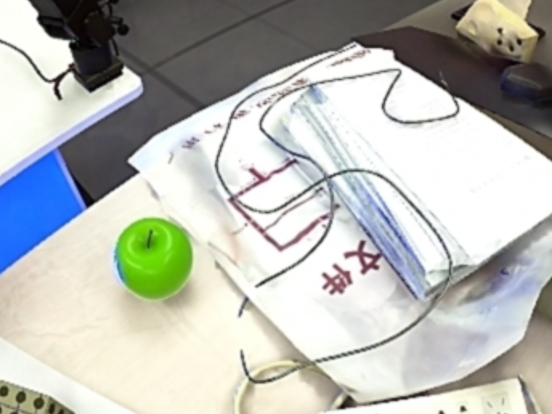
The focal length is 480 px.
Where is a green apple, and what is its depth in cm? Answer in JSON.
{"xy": [154, 268], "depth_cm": 42.7}
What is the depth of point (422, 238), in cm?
42.5
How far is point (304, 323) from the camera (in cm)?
44.1
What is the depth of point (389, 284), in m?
0.45
